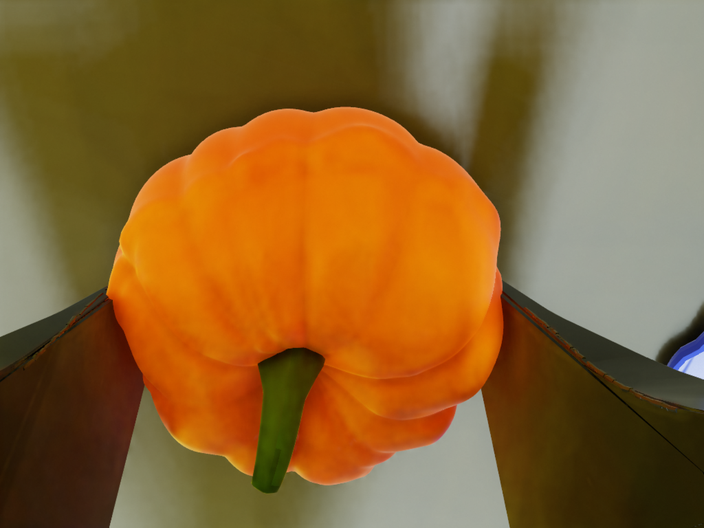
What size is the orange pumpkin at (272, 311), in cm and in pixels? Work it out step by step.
Real size ≈ 7.4 cm
Opposite edges: (142, 373), (495, 208)
Size in pixels = √((495 - 142)² + (373 - 208)²) = 390 px
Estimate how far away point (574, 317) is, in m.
0.183
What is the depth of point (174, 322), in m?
0.104
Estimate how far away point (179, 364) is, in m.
0.109
